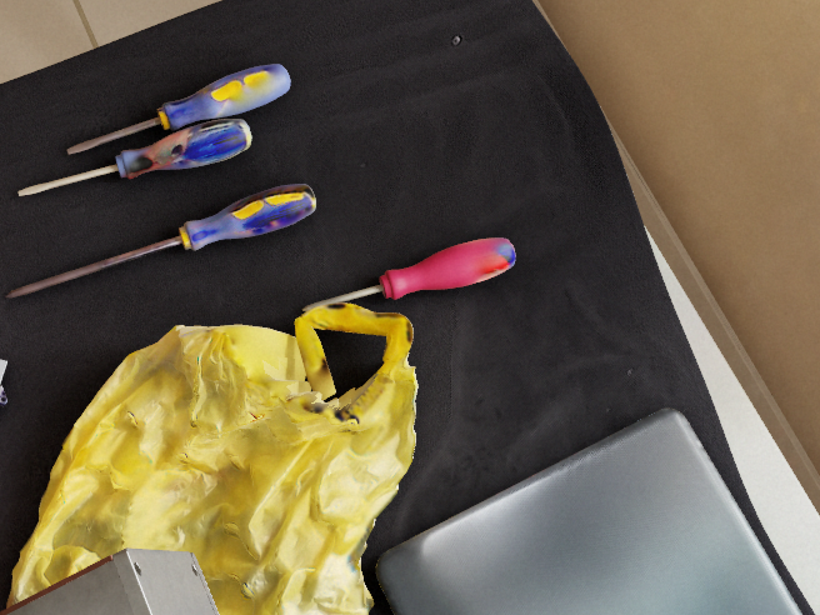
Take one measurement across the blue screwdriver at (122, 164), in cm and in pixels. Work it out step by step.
Physical size ≈ 16.7 cm
Edge pixels: (20, 190), (250, 132)
Size in the image = √((250 - 20)² + (190 - 132)²) = 237 px
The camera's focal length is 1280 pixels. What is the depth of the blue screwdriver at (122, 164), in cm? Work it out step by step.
Distance = focal length · physical size / size in the image = 1280 · 16.7 / 237 = 90.2 cm
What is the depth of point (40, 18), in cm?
184.3
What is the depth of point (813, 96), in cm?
136.9
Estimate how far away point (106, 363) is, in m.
0.860
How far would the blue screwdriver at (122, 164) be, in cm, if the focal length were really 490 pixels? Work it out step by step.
Distance = focal length · physical size / size in the image = 490 · 16.7 / 237 = 34.5 cm
